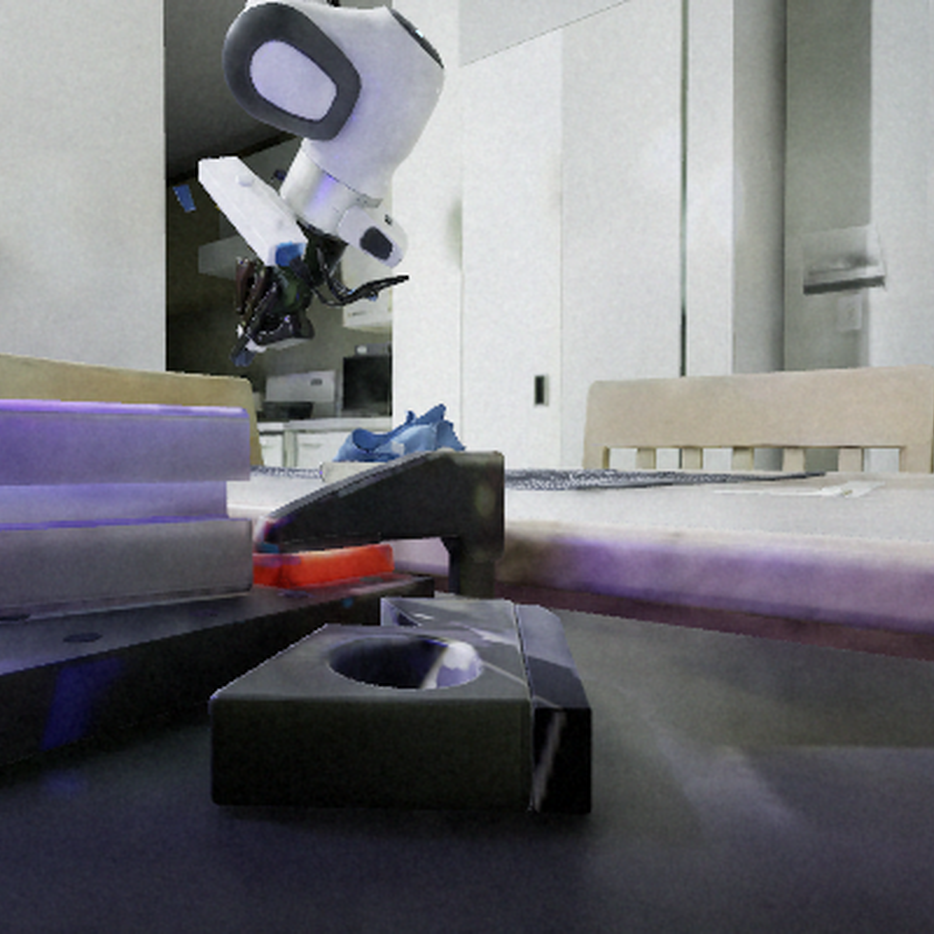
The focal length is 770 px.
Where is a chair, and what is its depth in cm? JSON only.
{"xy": [879, 416], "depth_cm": 91.1}
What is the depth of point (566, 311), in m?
2.359
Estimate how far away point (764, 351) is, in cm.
231.2
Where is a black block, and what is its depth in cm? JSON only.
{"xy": [393, 736], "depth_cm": 9.3}
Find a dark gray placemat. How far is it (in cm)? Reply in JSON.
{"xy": [545, 477], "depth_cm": 56.3}
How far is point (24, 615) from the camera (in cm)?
14.6
